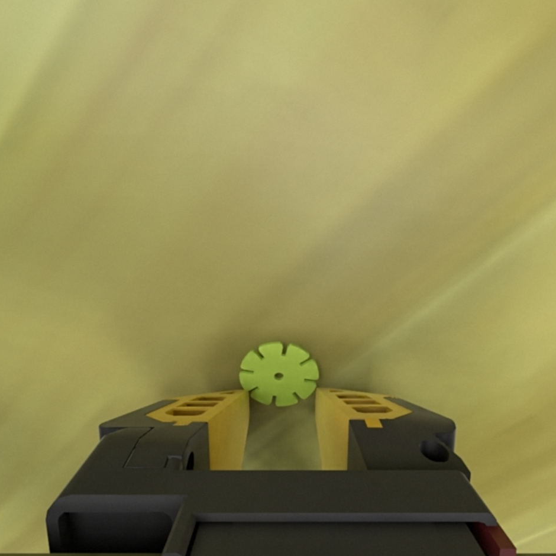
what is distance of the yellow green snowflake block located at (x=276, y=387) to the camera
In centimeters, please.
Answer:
13.2
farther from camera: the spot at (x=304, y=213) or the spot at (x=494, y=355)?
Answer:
spot at (x=494, y=355)
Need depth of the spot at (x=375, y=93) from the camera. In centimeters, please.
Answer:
8.8
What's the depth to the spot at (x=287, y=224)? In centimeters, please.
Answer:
10.5
